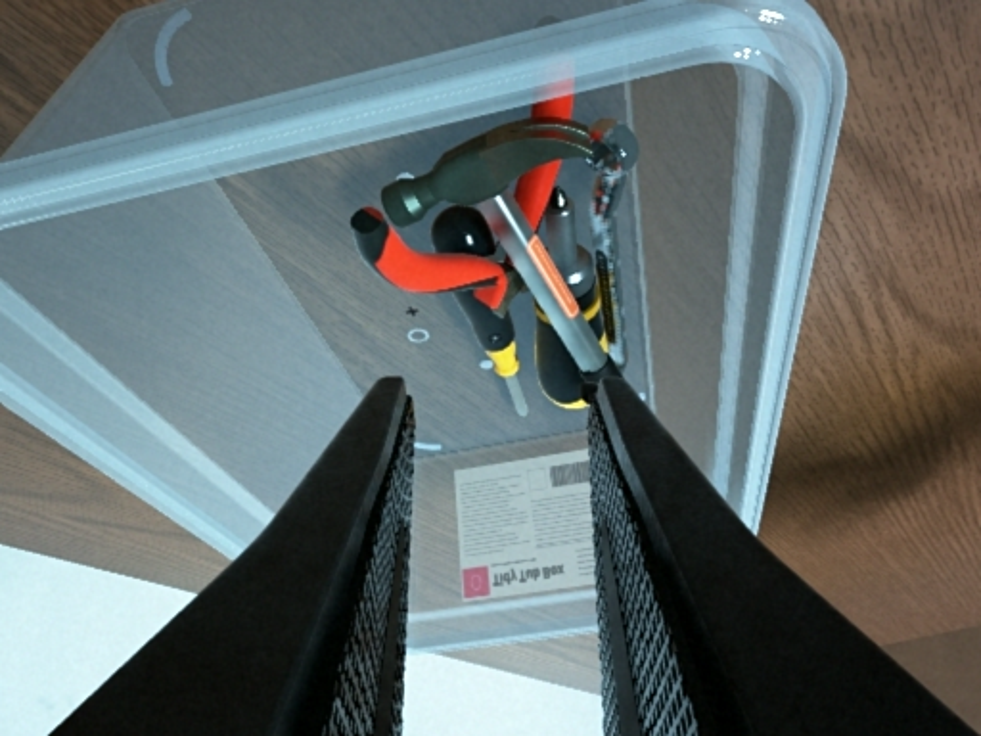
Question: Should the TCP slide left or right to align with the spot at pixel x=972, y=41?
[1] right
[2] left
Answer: [1] right

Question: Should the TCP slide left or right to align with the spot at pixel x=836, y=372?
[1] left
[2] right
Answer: [2] right

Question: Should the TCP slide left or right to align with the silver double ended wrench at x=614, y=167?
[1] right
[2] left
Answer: [1] right

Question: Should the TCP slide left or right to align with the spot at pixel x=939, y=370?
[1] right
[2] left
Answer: [1] right

